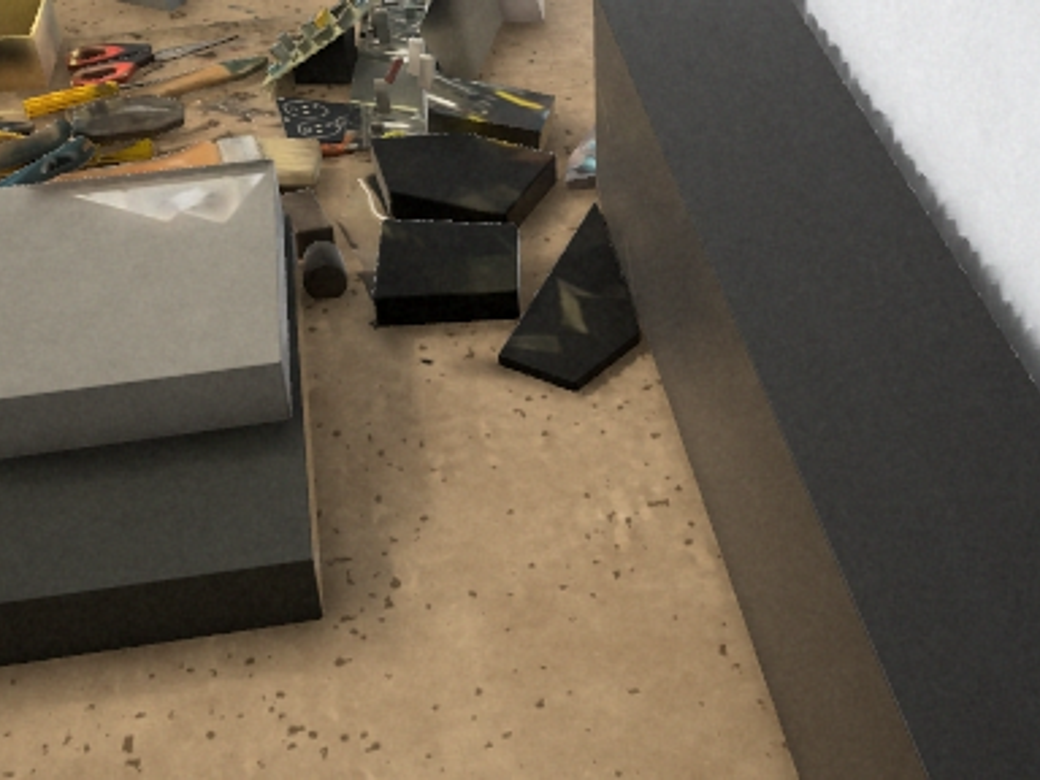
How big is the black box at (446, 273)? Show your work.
Actual size ≈ 8.6 cm
Edge pixels: (377, 273), (519, 273)
Apparent size = 519 - 377 = 142 px
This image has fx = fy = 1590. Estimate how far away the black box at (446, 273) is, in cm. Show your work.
Depth = focal length · actual size / apparent size = 1590 · 8.6 / 142 = 96.3 cm
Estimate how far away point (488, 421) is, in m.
0.886
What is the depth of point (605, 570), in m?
0.797
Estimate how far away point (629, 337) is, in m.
0.933
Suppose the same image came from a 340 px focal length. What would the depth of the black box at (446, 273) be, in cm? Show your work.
Depth = focal length · actual size / apparent size = 340 · 8.6 / 142 = 20.6 cm
